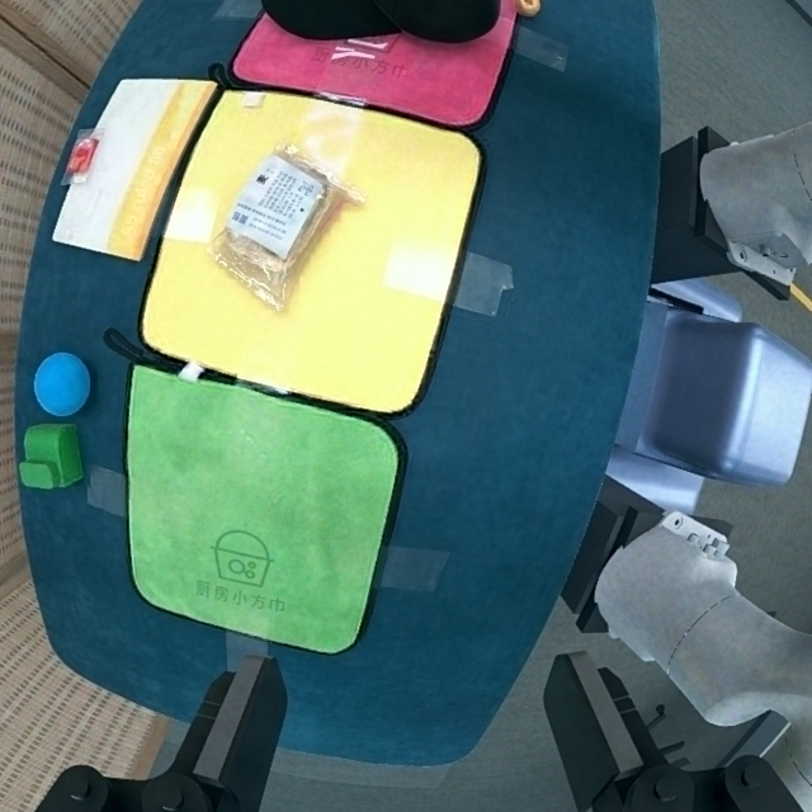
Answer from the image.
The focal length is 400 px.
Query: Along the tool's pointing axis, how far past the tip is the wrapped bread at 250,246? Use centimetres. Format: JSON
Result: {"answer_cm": 25.0}
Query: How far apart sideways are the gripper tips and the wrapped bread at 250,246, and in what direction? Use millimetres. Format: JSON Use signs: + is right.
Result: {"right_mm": -130}
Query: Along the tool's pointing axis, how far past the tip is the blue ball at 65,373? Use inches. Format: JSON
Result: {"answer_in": 8.6}
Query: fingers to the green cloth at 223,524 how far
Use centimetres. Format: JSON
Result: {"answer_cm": 34.6}
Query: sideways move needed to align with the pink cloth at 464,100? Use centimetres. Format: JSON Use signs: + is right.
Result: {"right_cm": 5.7}
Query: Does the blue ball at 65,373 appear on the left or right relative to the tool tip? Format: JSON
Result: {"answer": "left"}
